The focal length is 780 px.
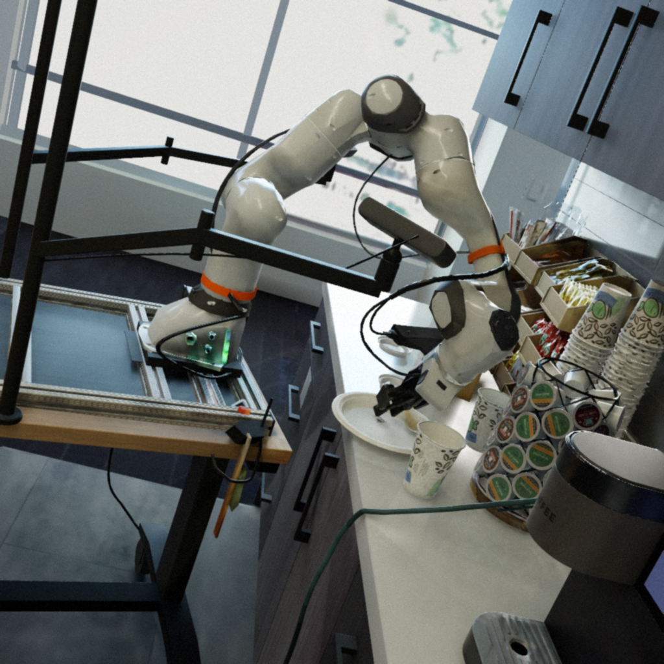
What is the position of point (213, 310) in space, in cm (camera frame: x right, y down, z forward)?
(-24.2, -4.3, 158.6)

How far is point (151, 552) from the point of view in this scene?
204.0cm

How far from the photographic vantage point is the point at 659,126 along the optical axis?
1.185 metres

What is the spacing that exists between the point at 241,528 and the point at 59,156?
169.4 cm

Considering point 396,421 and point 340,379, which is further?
point 340,379

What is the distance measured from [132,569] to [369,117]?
4.848 ft

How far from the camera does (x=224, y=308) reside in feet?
5.219

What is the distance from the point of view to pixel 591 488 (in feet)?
2.845

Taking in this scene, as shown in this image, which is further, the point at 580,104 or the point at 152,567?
the point at 152,567

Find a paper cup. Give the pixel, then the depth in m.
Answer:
(422, 471), 1.330 m

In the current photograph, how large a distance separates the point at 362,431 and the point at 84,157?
884mm

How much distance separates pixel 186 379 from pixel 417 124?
695 millimetres

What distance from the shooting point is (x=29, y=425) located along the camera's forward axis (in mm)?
1294

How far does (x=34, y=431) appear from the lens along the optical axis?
1301 mm

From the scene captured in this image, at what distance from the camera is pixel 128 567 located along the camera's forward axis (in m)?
2.224

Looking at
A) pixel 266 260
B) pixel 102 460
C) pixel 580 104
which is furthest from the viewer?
pixel 102 460

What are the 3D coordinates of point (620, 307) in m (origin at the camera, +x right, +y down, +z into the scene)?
(0.561, -0.047, 1.518)

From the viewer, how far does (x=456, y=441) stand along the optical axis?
4.481ft
